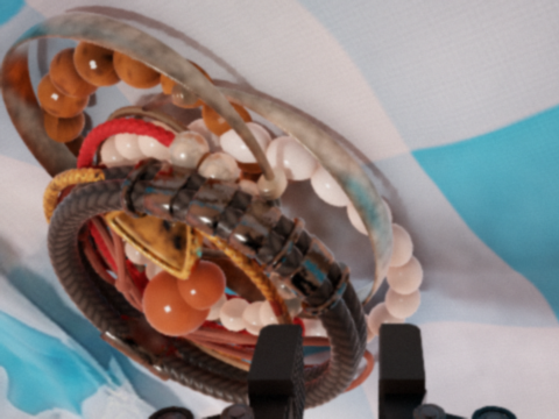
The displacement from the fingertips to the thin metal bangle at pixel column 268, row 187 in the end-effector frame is 1.3 cm to the left, 3.5 cm up and 0.7 cm forward.
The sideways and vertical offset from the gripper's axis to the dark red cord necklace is 3.2 cm to the left and 0.9 cm up.
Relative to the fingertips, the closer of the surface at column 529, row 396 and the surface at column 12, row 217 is the surface at column 529, row 396.
